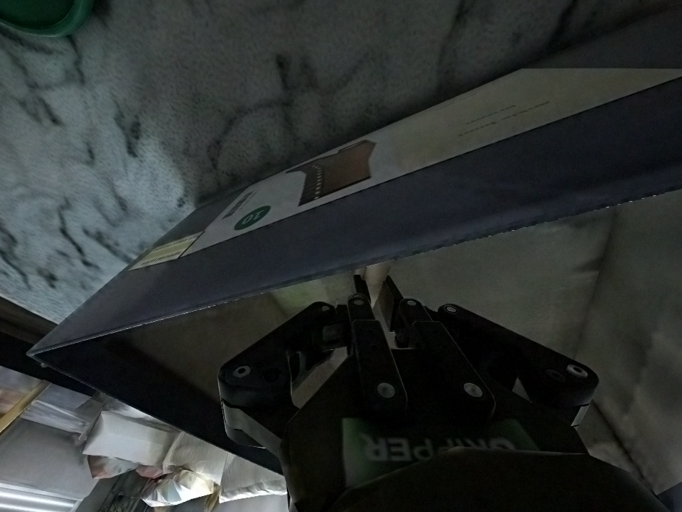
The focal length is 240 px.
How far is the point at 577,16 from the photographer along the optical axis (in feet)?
0.34

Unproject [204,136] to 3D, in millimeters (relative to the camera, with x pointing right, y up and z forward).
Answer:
(-84, 73, 148)

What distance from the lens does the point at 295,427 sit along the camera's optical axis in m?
0.06

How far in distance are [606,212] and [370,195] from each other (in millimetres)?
180

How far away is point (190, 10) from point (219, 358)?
0.640ft

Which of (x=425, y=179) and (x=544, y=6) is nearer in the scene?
(x=425, y=179)

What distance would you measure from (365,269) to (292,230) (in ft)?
0.27

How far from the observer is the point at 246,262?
0.226 ft

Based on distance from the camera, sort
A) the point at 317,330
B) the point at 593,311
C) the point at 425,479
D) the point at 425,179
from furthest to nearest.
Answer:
the point at 593,311
the point at 317,330
the point at 425,179
the point at 425,479

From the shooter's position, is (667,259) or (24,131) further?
(24,131)

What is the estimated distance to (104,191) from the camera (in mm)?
179

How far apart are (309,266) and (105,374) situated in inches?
5.03

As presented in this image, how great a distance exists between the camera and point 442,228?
4.6 centimetres

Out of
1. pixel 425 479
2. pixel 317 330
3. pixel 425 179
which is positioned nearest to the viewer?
pixel 425 479

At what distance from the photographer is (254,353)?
0.279 ft

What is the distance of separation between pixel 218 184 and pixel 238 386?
0.461 feet

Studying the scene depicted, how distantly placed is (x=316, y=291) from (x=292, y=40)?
173mm

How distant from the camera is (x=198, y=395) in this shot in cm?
15.0

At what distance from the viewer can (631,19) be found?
0.10 metres

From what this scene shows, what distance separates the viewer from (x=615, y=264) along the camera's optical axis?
0.539 feet

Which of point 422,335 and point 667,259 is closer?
point 422,335

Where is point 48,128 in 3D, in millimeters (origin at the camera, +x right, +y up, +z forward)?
(-187, 81, 154)

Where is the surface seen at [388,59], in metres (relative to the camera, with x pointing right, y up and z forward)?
(0.023, 0.096, 0.118)
